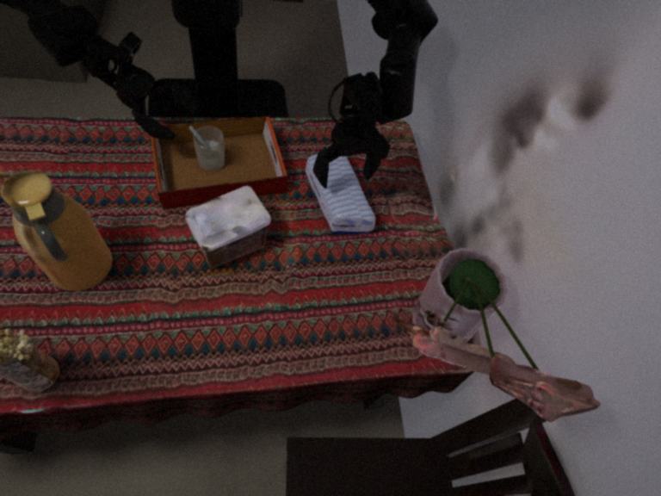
Tell me the distance from the viewpoint to the clear cup at pixel (210, 160). [metres] Roughly is fine. -> I'd say 1.17 m.
depth of the container at pixel (249, 240)
[metres] Roughly is fine. -> About 1.05 m from the camera.
At what distance from the camera does the artificial flowers at pixel (509, 376) appear, in metres? Roughly is fine. -> The camera is 0.61 m from the artificial flowers at pixel (509, 376).
Next, the distance between the yellow thermos jug at pixel (64, 224) and the yellow blossom branches at pixel (21, 345). [metres] Roughly is fine. -> Roughly 0.28 m in a straight line.
